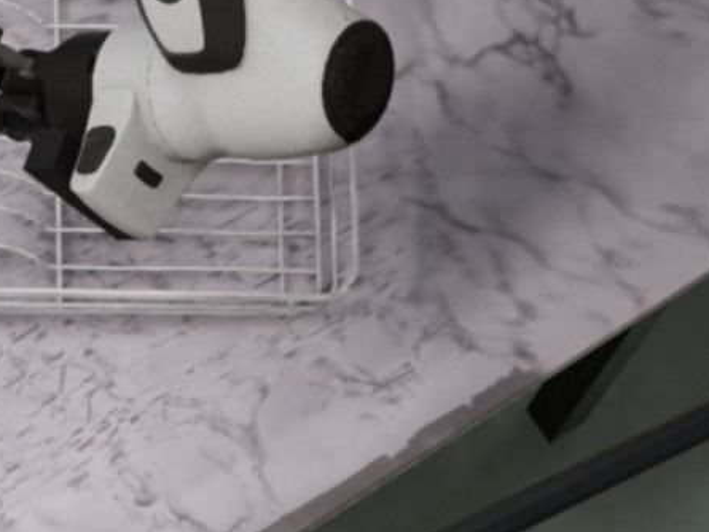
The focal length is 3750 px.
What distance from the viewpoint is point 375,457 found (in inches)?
106.06

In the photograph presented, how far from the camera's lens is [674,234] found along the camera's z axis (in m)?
2.79

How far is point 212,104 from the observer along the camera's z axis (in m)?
2.16

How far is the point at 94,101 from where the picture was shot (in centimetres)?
221.6

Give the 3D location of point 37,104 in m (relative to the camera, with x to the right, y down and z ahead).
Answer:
(-0.193, -0.098, 2.285)

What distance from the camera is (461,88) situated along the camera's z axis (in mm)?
2798

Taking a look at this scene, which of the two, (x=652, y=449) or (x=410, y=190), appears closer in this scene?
(x=652, y=449)

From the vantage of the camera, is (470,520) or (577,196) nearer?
(470,520)

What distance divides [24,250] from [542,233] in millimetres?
389

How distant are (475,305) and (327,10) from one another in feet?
2.12

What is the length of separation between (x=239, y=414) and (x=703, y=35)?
0.47 m

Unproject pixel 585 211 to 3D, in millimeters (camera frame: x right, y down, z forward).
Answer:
(171, -41, 2781)

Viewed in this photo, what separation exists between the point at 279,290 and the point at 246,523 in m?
0.18

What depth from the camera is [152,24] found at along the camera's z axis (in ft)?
7.05

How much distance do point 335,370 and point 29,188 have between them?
258mm

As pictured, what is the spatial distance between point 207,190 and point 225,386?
0.15 m

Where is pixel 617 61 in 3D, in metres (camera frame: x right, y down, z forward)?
(0.198, -0.154, 2.824)

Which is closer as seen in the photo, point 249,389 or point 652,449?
point 652,449

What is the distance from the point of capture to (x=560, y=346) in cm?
274.3

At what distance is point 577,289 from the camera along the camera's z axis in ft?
9.05

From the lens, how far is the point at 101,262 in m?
2.71
